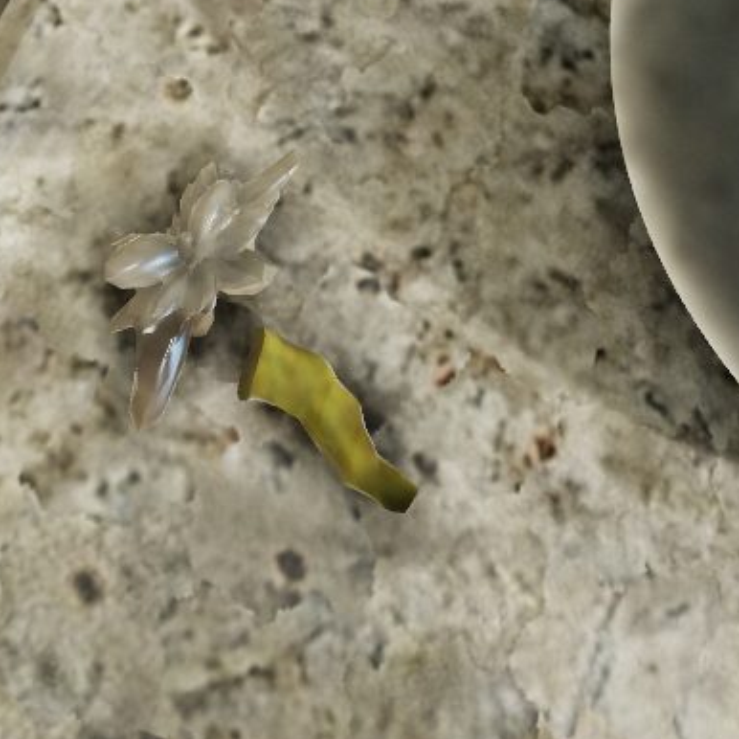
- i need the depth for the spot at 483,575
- 132 mm
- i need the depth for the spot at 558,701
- 135 mm
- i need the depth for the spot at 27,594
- 110 mm
